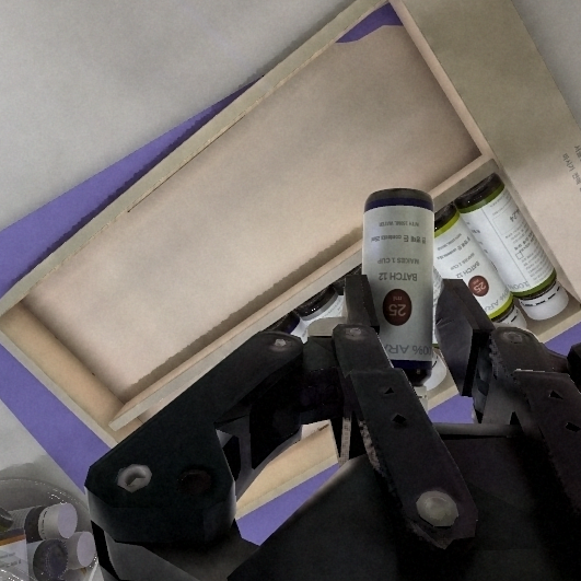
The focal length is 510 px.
The along-axis distance from the fingertips to the white bottle at (501, 239) works out to 3.0 inches.
For alignment with the white bottle at (501, 239), the direction of travel is right.
